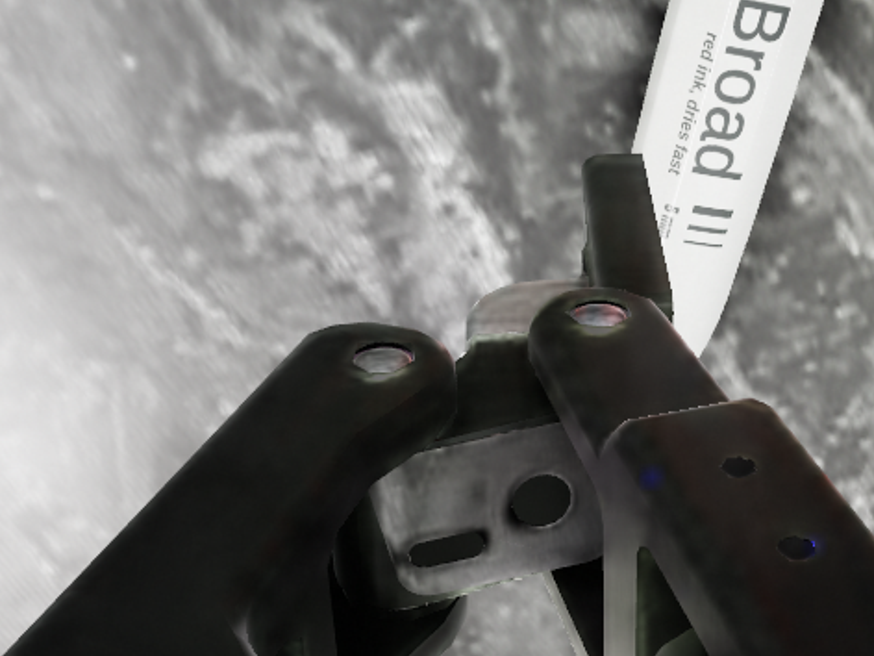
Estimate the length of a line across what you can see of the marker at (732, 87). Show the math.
Real size ~ 2.1 cm
Edge pixels: (653, 66), (792, 103)
Size in pixels = sqrt((792 - 653)**2 + (103 - 66)**2) = 144 px
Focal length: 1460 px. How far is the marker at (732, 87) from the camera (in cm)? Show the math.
Distance from the camera = focal length * real size / size in pixels = 1460 * 2.1 / 144 = 21.3 cm
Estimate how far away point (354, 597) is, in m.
0.123
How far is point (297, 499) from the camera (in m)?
0.101
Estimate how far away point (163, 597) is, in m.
0.092
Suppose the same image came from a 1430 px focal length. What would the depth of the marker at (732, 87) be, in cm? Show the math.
Distance from the camera = focal length * real size / size in pixels = 1430 * 2.1 / 144 = 20.9 cm
